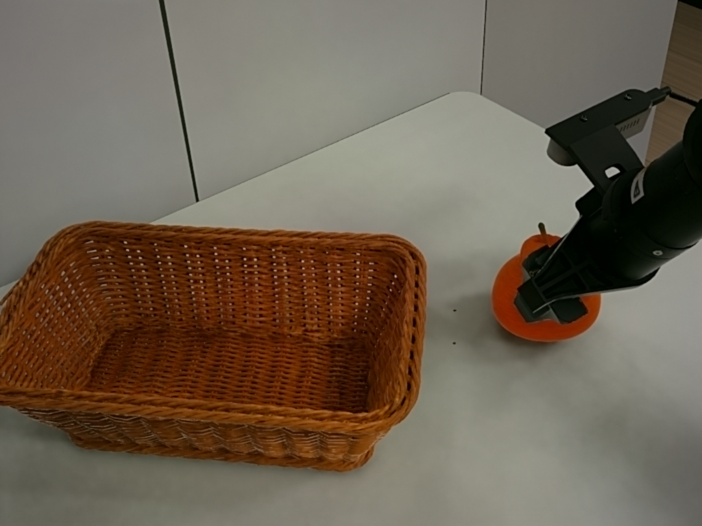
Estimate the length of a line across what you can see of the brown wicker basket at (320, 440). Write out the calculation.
Real size ≈ 18.0 cm
Edge pixels: (206, 459), (216, 227)
Apparent size = √((216 - 206)² + (459 - 227)²) = 232 px
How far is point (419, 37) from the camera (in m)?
0.96
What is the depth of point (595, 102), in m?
1.25
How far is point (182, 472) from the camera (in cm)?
61.9
